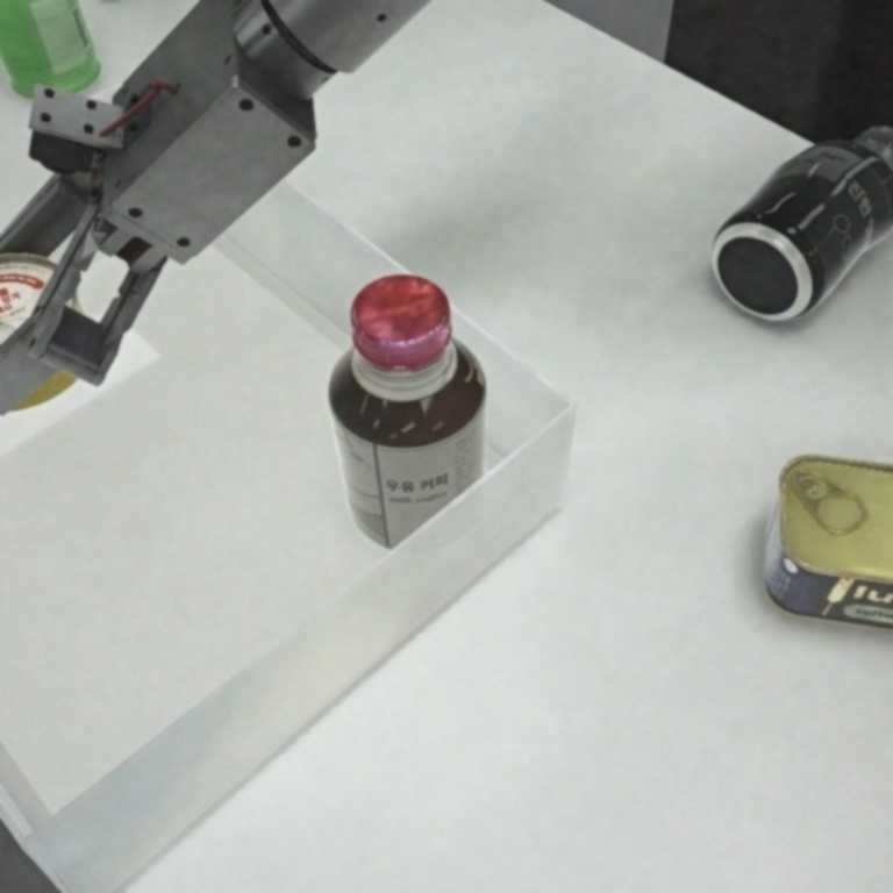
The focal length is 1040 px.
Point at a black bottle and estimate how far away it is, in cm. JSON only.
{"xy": [769, 258], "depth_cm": 53.3}
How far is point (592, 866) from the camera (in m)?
0.400
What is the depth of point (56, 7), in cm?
66.1
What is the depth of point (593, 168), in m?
0.651
